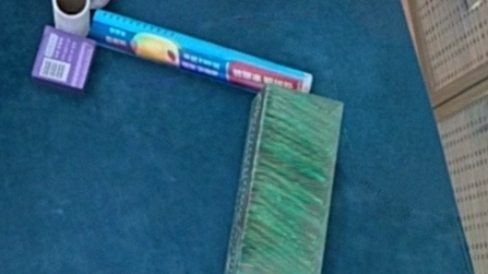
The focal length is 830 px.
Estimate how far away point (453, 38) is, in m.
1.778
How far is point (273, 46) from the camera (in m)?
1.134
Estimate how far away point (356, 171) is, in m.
1.111
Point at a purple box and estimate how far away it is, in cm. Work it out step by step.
Pixel: (66, 67)
Opposite edges: (56, 89), (72, 33)
Size in pixels = √((72 − 56)² + (89 − 33)²) = 58 px
Physical size ≈ 7.4 cm
Distance from the camera = focal length × physical size / size in pixels = 830 × 7.4 / 58 = 105.9 cm
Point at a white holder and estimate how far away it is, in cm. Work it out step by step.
Pixel: (80, 25)
Opposite edges: (53, 9), (89, 9)
Size in pixels = 89 − 53 = 36 px
Physical size ≈ 4.3 cm
Distance from the camera = focal length × physical size / size in pixels = 830 × 4.3 / 36 = 99.1 cm
